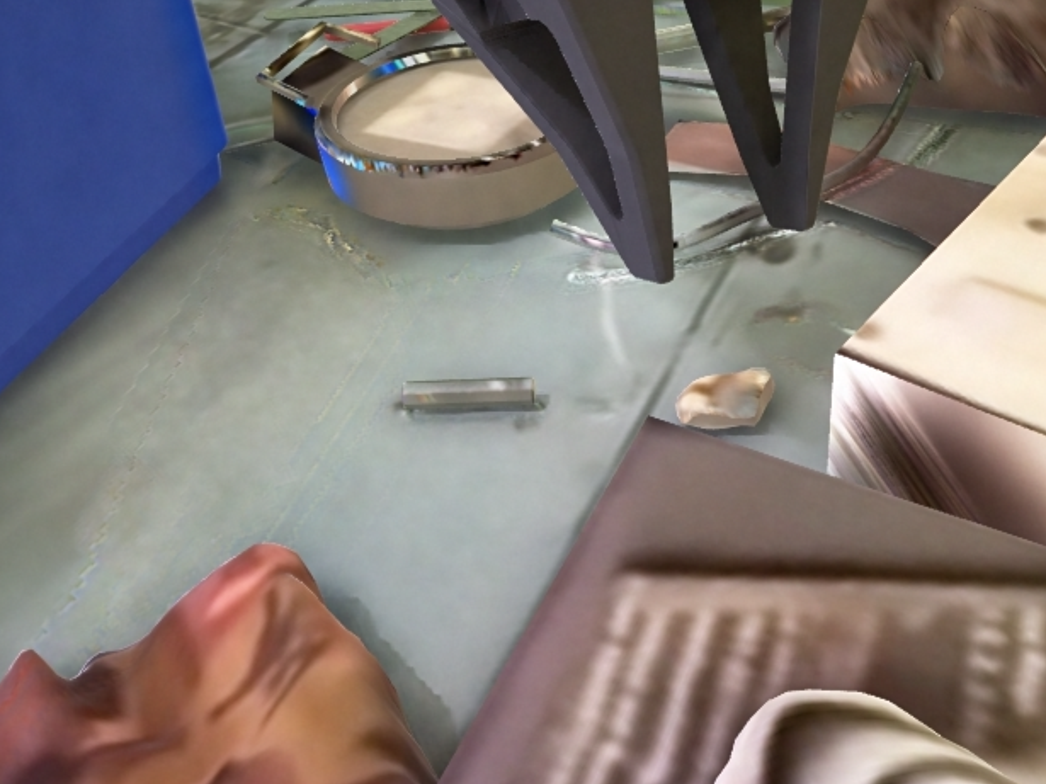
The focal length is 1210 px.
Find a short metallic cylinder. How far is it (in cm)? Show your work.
Position in the image: (410, 395)
Endpoints: (401, 395), (535, 390)
Apparent size = √((535 - 401)² + (395 - 390)²) = 134 px
True size ≈ 3.4 cm
Depth = focal length · true size / apparent size = 1210 · 3.4 / 134 = 30.7 cm
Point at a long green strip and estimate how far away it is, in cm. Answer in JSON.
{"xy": [402, 7], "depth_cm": 50.8}
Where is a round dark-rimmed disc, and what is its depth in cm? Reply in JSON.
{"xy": [429, 128], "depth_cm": 38.3}
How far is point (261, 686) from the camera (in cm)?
21.6
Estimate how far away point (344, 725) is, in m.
0.20
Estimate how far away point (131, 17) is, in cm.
35.0
